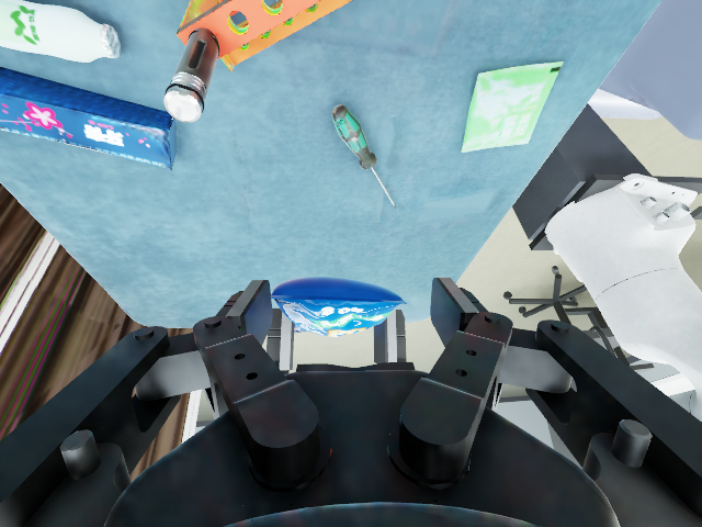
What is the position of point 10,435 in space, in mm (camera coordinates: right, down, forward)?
(-66, 33, 64)

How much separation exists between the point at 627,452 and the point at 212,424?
8.3 cm

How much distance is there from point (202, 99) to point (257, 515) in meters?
0.18

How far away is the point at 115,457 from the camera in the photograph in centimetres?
6.8

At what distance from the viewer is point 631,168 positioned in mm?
531

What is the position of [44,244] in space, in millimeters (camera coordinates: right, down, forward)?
(-800, -50, 862)

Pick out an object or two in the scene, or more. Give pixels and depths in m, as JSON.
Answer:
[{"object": "green flat packet", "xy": [523, 98], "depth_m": 0.367}, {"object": "green handled screwdriver", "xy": [344, 130], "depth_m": 0.362}, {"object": "dark blue box", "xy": [51, 99], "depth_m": 0.301}, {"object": "blue cookie pack", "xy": [328, 310], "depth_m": 0.134}]

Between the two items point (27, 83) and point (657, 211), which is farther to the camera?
point (657, 211)

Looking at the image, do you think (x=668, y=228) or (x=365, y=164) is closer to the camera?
(x=365, y=164)

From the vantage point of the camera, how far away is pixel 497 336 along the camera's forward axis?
0.10 meters

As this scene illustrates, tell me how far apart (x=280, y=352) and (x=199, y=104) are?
0.436 ft

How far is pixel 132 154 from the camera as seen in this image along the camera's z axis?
350mm

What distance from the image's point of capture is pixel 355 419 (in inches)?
2.70

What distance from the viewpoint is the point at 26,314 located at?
792 mm

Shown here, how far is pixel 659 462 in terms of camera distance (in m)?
0.06

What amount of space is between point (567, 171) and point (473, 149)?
0.21 m

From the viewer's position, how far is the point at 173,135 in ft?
1.18

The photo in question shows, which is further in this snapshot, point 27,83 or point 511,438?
point 27,83
